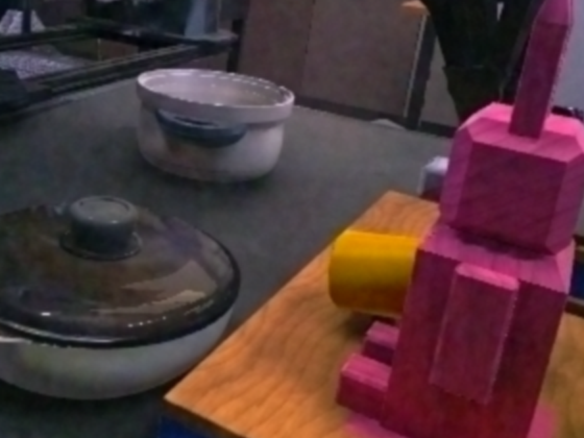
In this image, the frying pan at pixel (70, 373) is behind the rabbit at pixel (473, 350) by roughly 5 cm.
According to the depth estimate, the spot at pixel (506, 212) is 17 cm from the camera.
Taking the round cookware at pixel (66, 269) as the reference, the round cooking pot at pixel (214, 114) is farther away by 20 cm.
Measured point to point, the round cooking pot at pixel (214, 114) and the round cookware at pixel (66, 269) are 22 cm apart.
